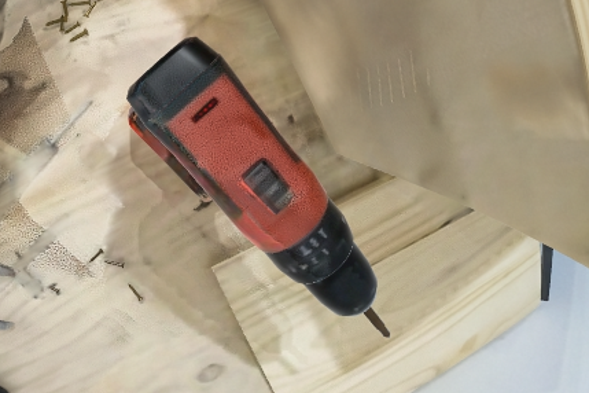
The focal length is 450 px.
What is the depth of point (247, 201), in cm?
22.5
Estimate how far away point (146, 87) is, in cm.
19.1
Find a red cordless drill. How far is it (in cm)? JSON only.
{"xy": [206, 120], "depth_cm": 20.4}
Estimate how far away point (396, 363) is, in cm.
61.1
